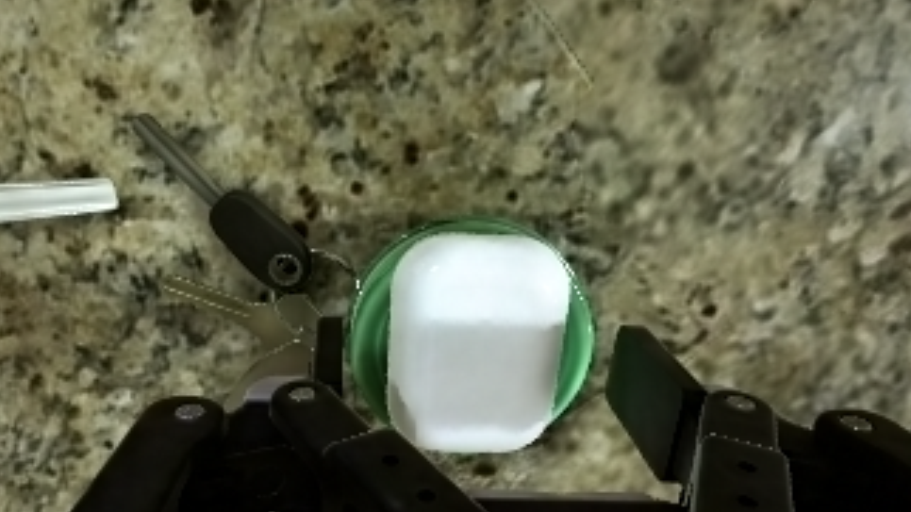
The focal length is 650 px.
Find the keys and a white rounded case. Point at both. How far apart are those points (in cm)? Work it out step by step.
Keys: pixel (284, 329), depth ≈ 19.4 cm
White rounded case: pixel (505, 301), depth ≈ 15.6 cm
Gap in the image plane ≈ 5.9 cm
Depth gap = 19.4 - 15.6 = 3.8 cm
Total distance = sqrt(gap in the image plane^2 + depth gap^2) = sqrt(5.9^2 + 3.8^2) = 7.0 cm
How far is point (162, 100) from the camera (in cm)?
17.4
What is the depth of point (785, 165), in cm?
18.3
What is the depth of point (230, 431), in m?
0.115
